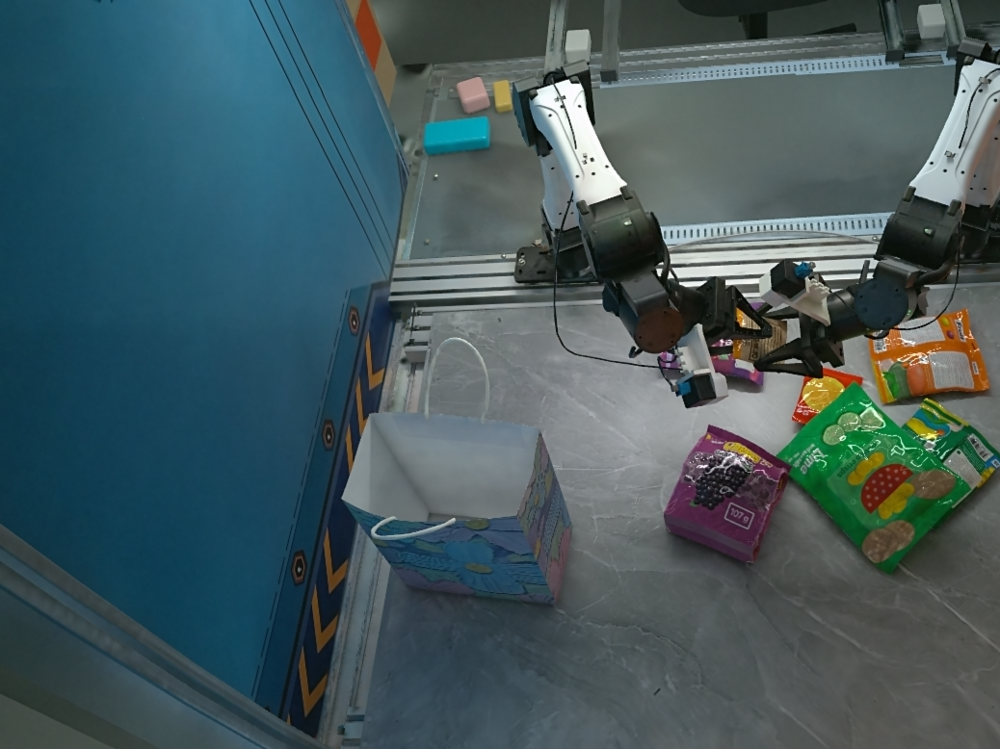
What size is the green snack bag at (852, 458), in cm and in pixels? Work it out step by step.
True size ≈ 21.9 cm
Endpoints: (811, 418), (927, 530)
Apparent size = √((927 − 811)² + (530 − 418)²) = 161 px
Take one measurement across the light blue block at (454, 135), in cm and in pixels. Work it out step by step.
True size ≈ 12.1 cm
Endpoints: (424, 139), (490, 131)
Apparent size = √((490 − 424)² + (139 − 131)²) = 66 px
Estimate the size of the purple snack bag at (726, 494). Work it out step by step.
True size ≈ 16.0 cm
Endpoints: (706, 545), (748, 441)
Apparent size = √((748 − 706)² + (545 − 441)²) = 112 px
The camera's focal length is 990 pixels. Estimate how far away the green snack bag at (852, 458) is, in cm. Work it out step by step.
Distance from the camera = focal length × true size ÷ apparent size = 990 × 21.9 ÷ 161 = 134.7 cm
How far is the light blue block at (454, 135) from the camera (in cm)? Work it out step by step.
Distance from the camera = focal length × true size ÷ apparent size = 990 × 12.1 ÷ 66 = 181.5 cm
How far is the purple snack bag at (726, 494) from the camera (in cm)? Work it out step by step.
Distance from the camera = focal length × true size ÷ apparent size = 990 × 16.0 ÷ 112 = 141.4 cm
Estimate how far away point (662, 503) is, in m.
1.372
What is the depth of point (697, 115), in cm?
178.9
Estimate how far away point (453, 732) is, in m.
1.235
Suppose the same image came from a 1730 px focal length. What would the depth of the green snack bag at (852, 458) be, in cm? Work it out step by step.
Distance from the camera = focal length × true size ÷ apparent size = 1730 × 21.9 ÷ 161 = 235.3 cm
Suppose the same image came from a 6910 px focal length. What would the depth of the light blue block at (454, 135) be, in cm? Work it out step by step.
Distance from the camera = focal length × true size ÷ apparent size = 6910 × 12.1 ÷ 66 = 1266.8 cm
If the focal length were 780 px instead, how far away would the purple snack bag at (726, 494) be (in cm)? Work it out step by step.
Distance from the camera = focal length × true size ÷ apparent size = 780 × 16.0 ÷ 112 = 111.4 cm
